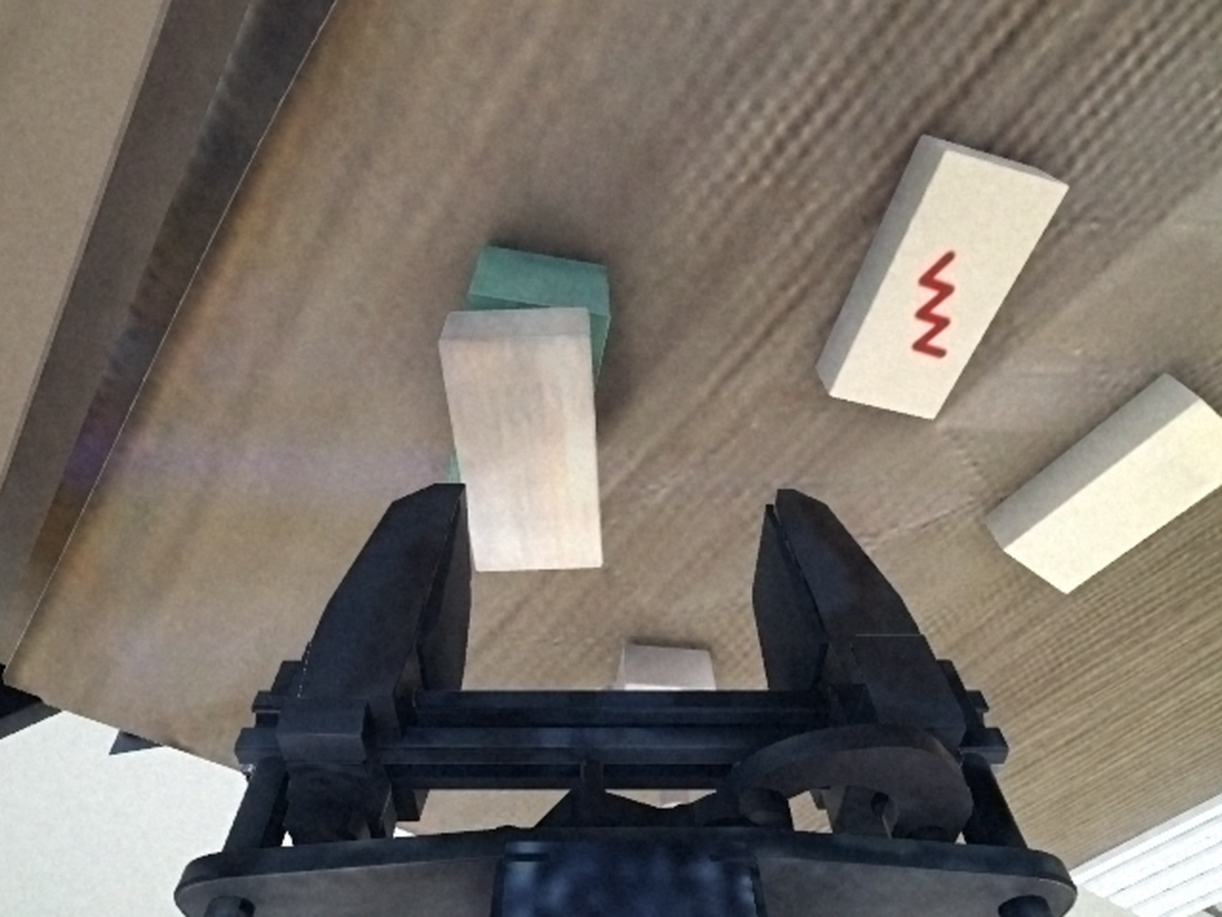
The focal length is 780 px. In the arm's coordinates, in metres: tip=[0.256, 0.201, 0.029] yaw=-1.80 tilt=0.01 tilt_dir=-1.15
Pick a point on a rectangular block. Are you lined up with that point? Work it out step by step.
Rectangular block: at (485, 356)
Going straight down, the gripper lands at: (603, 354)
Gap right in the picture ≈ -0.025 m
Gap up in the picture ≈ 0.022 m
Picture right, in the arm's axes = (cos(yaw), sin(yaw)) = (cos(-1.80), sin(-1.80)) = (-0.227, -0.974)
Picture up, in the arm's axes = (-sin(yaw), cos(yaw)) = (0.974, -0.227)
Move = gap right × picture right + gap up × picture up = -0.025 × (-0.227, -0.974) + 0.022 × (0.974, -0.227) = (0.027, 0.019) m
Target = tip + move = (0.256, 0.201) + (0.027, 0.019) = (0.283, 0.220) m
Distance to move = √(0.027² + 0.019²) = 0.033 m
Lined up (within 0.02 m)? 0.033 ≥ 0.02, so no
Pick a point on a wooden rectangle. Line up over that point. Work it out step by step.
Wooden rectangle: at (917, 327)
Going straight down, the gripper lands at: (603, 354)
Gap right in the picture ≈ 0.074 m
Gap up in the picture ≈ 0.014 m
Picture right, in the arm's axes = (cos(yaw), sin(yaw)) = (cos(-1.80), sin(-1.80)) = (-0.227, -0.974)
Picture up, in the arm's axes = (-sin(yaw), cos(yaw)) = (0.974, -0.227)
Move = gap right × picture right + gap up × picture up = 0.074 × (-0.227, -0.974) + 0.014 × (0.974, -0.227) = (-0.003, -0.075) m
Target = tip + move = (0.256, 0.201) + (-0.003, -0.075) = (0.253, 0.126) m
Distance to move = √((-0.003)² + (-0.075)²) = 0.075 m
Lined up before the move (within 0.02 m)? 0.075 ≥ 0.02, so no
